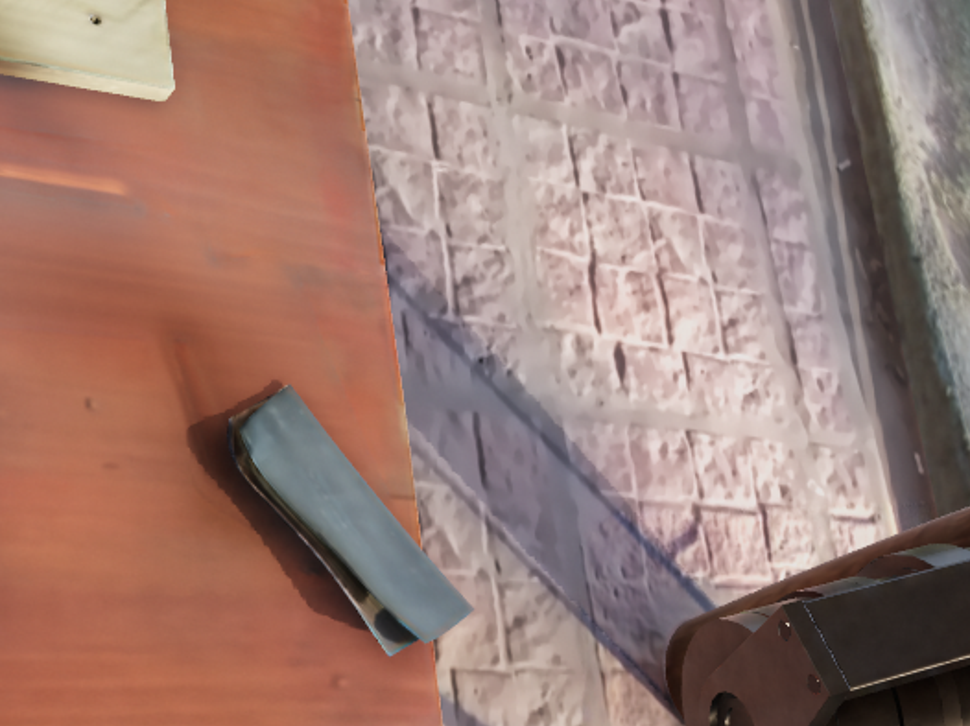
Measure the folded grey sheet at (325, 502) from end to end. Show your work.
True size ≈ 12.9 cm
Edge pixels: (248, 407), (437, 639)
Size in pixels = √((437 − 248)² + (639 − 407)²) = 299 px
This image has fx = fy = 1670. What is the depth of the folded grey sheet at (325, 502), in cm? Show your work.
Distance = focal length × true size / size in pixels = 1670 × 12.9 / 299 = 72.1 cm
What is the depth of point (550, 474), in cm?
182.3
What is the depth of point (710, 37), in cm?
220.4
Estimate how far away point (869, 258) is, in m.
2.234
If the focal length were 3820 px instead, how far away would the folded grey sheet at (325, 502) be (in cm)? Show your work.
Distance = focal length × true size / size in pixels = 3820 × 12.9 / 299 = 164.8 cm
